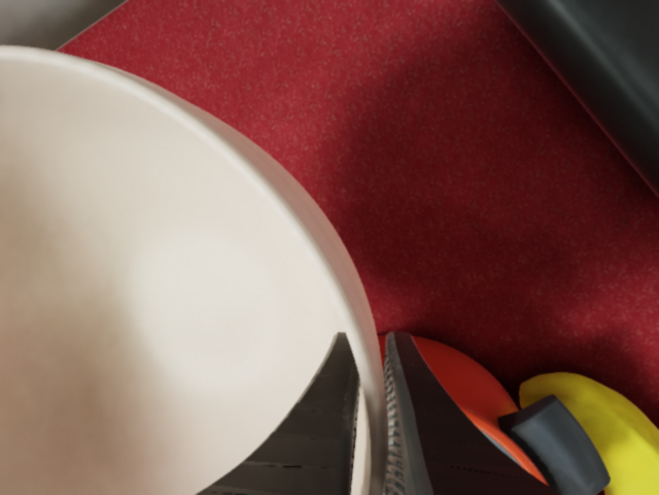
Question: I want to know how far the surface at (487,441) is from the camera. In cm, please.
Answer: 7.5 cm

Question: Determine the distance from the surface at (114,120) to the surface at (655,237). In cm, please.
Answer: 23.1 cm

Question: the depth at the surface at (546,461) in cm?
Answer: 19.6 cm

